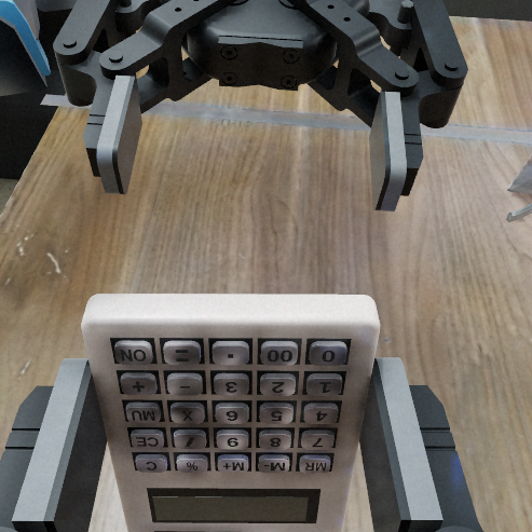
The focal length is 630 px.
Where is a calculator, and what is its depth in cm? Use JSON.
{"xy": [218, 457], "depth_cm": 14.0}
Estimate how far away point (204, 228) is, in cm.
44.6
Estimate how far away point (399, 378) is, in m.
0.123
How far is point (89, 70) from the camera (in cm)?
22.7
